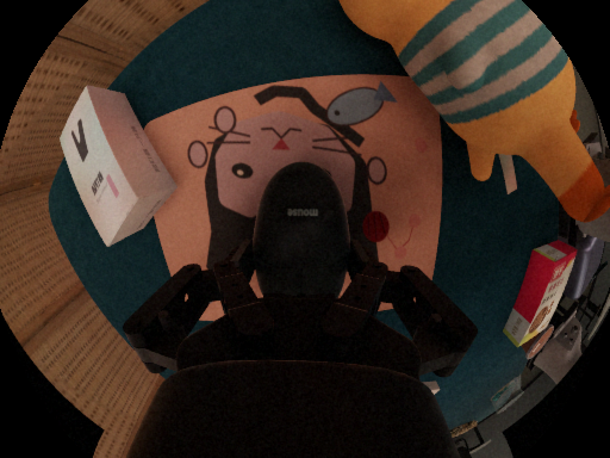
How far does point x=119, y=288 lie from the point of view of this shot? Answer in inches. approx. 7.8 inches
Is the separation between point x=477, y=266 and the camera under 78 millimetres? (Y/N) N
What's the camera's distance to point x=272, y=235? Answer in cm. approx. 12.4 centimetres
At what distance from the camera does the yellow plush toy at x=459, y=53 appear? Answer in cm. approx. 5.1 centimetres
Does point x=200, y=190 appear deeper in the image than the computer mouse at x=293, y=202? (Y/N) Y
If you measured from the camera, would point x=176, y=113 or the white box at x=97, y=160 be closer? the white box at x=97, y=160
